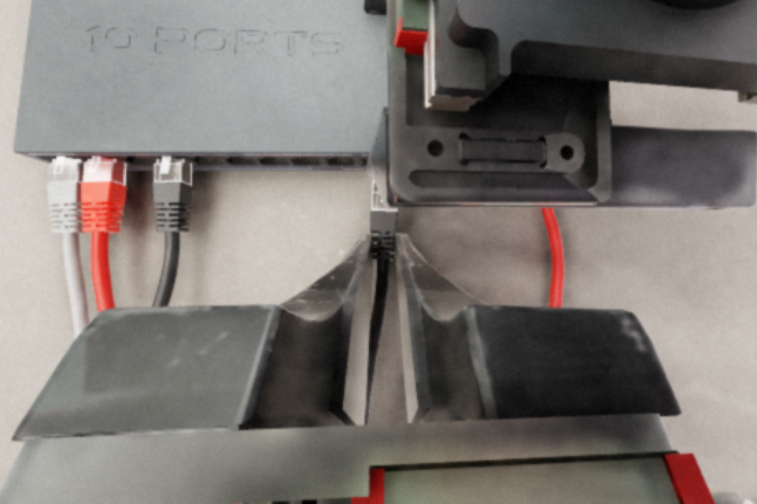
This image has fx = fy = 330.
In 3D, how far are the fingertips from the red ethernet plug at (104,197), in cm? roughly 12.0 centimeters
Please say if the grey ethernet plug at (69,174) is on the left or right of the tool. left
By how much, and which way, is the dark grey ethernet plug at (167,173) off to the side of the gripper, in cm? 9.3 centimeters left
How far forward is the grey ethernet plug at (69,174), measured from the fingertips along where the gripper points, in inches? roughly 0.9 inches
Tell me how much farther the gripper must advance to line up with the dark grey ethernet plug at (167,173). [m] roughly 0.023 meters
